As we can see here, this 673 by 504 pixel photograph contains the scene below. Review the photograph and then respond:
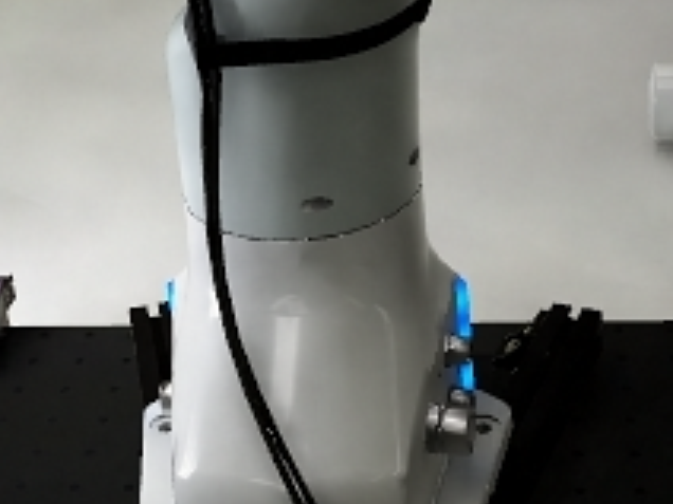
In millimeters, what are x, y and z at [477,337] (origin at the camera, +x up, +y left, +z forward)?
(-52, -86, 863)

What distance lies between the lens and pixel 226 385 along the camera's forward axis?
0.608m

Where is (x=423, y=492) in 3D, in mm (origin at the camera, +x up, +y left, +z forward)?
(-107, -39, 631)

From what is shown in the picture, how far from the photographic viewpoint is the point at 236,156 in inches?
23.23

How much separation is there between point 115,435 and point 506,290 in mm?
355

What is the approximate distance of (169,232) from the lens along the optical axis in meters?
1.157

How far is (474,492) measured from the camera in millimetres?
655

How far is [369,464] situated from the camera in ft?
1.932

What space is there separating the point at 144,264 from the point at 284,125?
0.558 metres

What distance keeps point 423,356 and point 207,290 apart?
3.96 inches

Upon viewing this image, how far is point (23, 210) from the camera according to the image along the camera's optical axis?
121.0 centimetres

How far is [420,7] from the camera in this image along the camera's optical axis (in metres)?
0.574

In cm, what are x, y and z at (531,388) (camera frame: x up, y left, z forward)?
(-7.5, -10.7, 77.6)

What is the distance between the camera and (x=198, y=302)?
25.01 inches

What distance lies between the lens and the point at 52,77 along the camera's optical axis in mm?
1467
